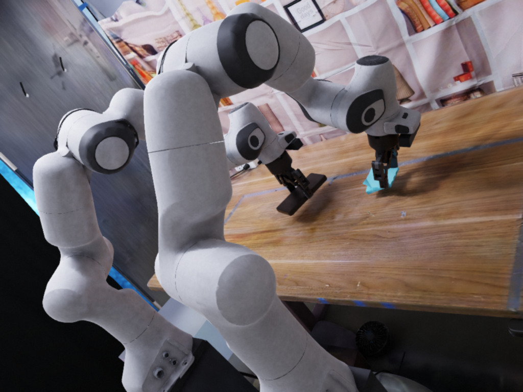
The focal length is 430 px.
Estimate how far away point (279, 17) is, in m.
0.713
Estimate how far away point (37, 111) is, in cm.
254.7
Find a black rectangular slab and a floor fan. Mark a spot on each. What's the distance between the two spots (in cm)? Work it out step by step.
Black rectangular slab: pixel (288, 206), depth: about 129.0 cm
Floor fan: pixel (377, 335), depth: about 186.2 cm
Gap in the image plane: about 70.9 cm
Depth gap = 186.2 - 129.0 = 57.2 cm
Distance = sqrt(gap in the image plane^2 + depth gap^2) = sqrt(70.9^2 + 57.2^2) = 91.1 cm
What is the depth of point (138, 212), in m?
2.908
